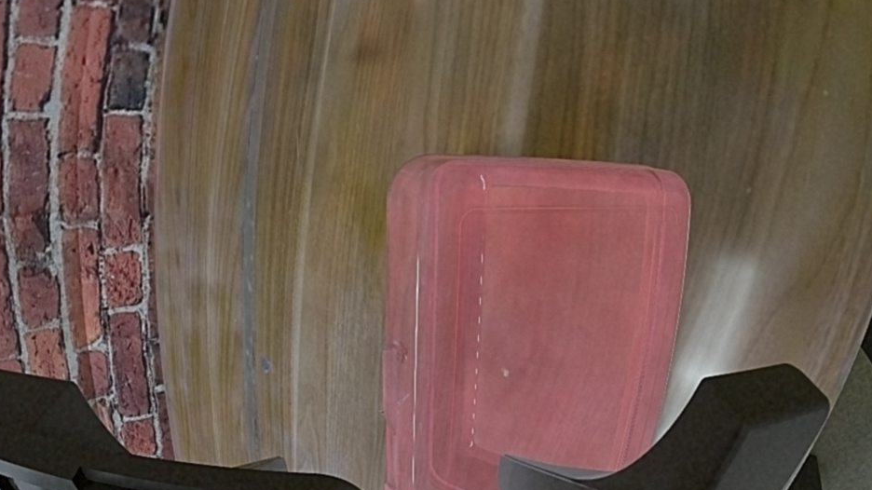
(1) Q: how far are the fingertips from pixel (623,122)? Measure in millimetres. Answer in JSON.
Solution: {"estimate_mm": 197}
